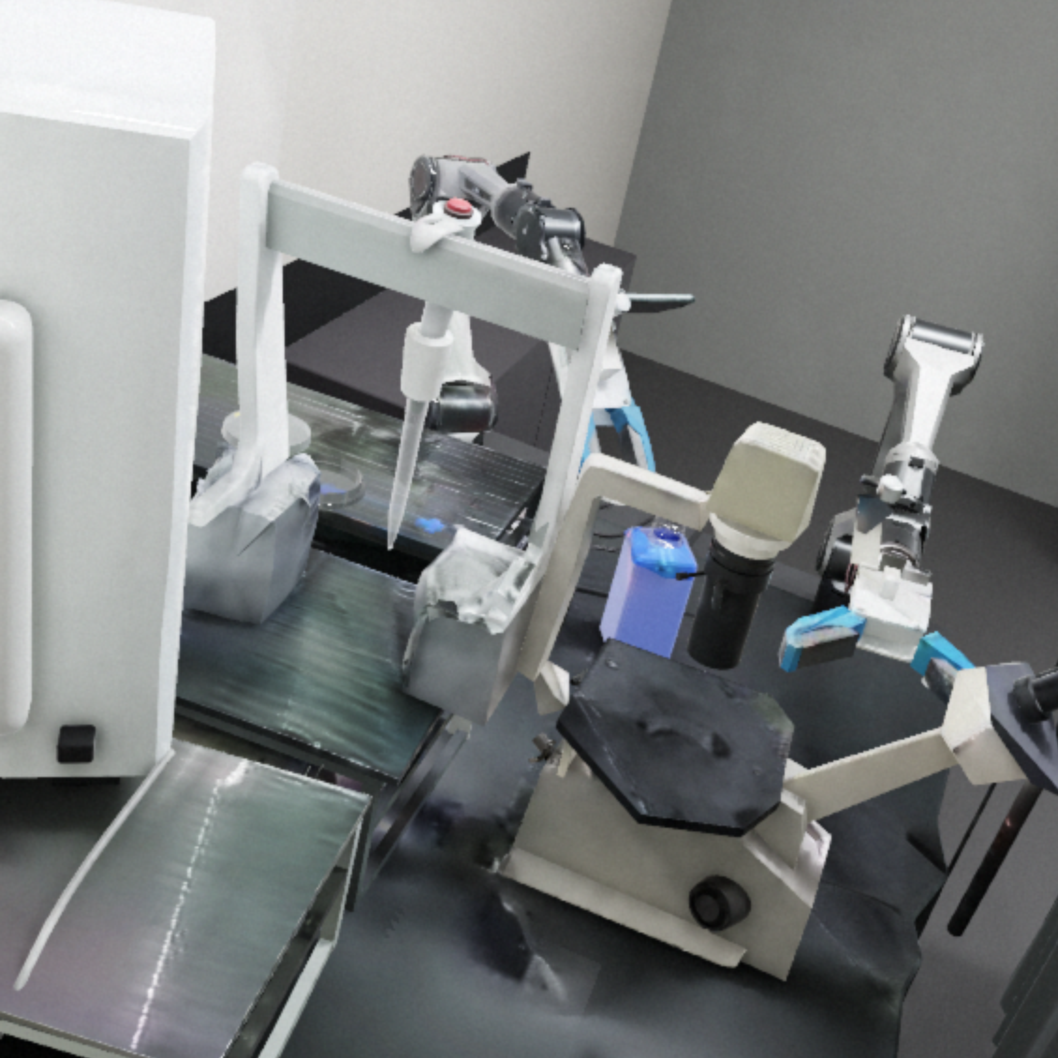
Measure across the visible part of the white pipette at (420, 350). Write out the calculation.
Real size: about 3.6 cm
Edge pixels: (404, 348), (449, 355)
Apparent size = sqrt((449 - 404)^2 + (355 - 348)^2) = 46 px
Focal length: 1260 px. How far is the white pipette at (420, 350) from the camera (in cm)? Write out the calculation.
Depth = focal length * real size / apparent size = 1260 * 3.6 / 46 = 98.6 cm
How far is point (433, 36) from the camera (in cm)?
225.8
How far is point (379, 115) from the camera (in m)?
2.15
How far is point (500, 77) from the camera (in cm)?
267.1
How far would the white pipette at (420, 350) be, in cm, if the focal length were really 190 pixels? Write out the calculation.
Depth = focal length * real size / apparent size = 190 * 3.6 / 46 = 14.9 cm
